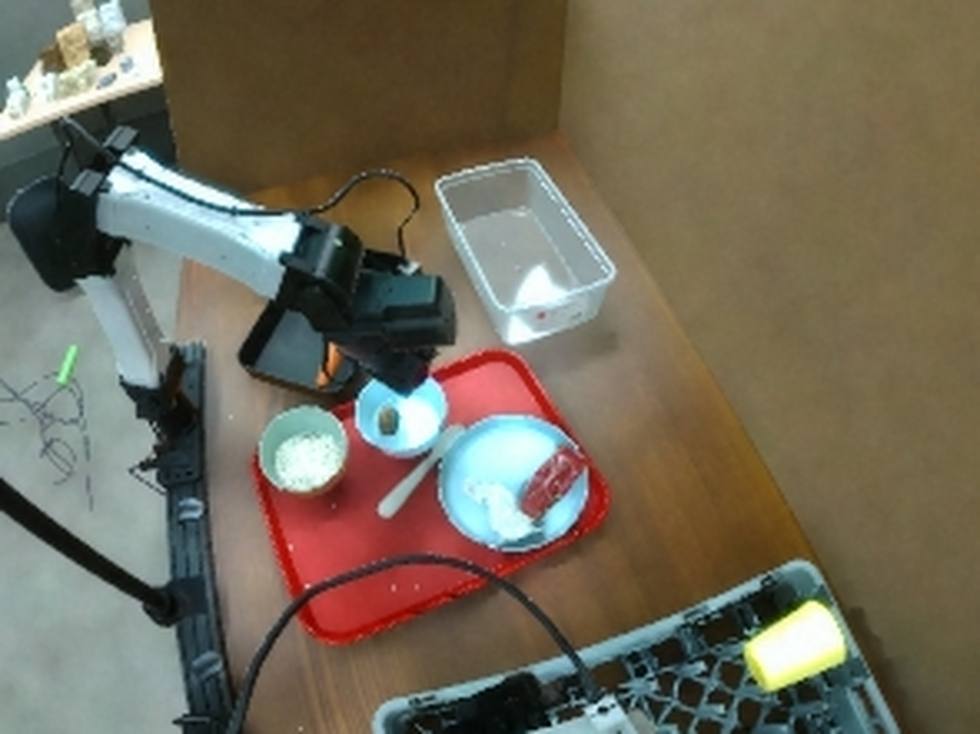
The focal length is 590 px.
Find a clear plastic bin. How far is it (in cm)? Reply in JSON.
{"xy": [490, 214], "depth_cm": 105.4}
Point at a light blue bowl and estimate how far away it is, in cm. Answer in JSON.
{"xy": [416, 416], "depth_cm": 76.4}
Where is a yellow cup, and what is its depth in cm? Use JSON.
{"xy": [798, 636], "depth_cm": 46.5}
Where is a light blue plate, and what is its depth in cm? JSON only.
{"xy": [499, 443], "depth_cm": 74.9}
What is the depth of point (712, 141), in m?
0.73
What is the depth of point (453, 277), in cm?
95.1
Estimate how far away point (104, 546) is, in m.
1.19
